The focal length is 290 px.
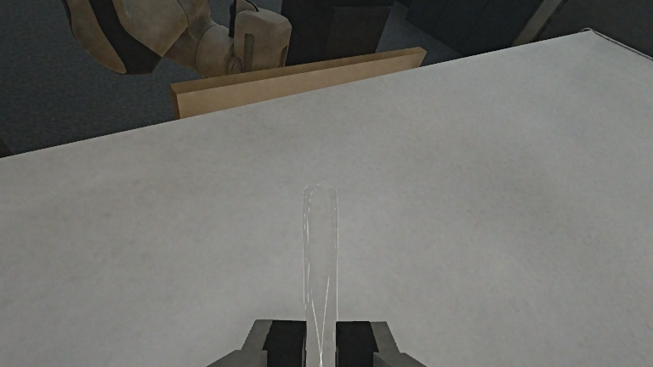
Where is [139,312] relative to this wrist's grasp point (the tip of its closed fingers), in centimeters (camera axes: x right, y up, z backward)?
(-8.0, -0.8, -3.8)

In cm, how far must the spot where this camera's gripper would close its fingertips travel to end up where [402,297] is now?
8.5

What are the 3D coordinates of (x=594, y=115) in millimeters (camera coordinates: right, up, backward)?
(386, 98, -413)

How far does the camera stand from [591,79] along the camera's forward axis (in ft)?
1.73

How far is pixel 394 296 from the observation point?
6.19 inches

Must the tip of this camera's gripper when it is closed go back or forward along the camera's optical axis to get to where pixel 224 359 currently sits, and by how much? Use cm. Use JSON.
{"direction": "back", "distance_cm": 2.4}

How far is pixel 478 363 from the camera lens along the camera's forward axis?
0.475ft

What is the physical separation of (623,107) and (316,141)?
1.818 feet

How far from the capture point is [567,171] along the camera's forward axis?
0.29 metres

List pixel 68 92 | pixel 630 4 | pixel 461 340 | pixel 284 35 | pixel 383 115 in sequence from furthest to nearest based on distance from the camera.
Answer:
pixel 68 92, pixel 630 4, pixel 284 35, pixel 383 115, pixel 461 340

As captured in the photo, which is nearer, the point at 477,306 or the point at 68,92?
the point at 477,306

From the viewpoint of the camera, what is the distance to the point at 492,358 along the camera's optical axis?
5.84 inches

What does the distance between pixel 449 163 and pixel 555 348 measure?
5.65 inches

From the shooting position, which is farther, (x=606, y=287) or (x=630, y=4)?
(x=630, y=4)

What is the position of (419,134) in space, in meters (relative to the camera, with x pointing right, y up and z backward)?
(0.087, 0.046, -0.269)

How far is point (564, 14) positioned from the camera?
937 mm

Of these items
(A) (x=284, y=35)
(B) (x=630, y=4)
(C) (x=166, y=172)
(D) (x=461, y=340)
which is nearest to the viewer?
(D) (x=461, y=340)

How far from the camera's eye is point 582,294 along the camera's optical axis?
19.0 cm

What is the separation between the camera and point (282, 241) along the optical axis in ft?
0.53

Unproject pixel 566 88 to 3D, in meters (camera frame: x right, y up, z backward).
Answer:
(0.385, 0.152, -0.459)

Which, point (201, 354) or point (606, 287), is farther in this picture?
point (606, 287)

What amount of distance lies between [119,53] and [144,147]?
0.24m

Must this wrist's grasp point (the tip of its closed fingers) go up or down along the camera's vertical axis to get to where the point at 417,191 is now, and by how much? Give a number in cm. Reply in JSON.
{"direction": "up", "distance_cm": 4.1}

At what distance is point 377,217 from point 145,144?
0.16 metres

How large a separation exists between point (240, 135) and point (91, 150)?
0.289 ft

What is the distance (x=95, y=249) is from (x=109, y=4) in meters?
0.28

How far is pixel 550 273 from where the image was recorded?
0.642ft
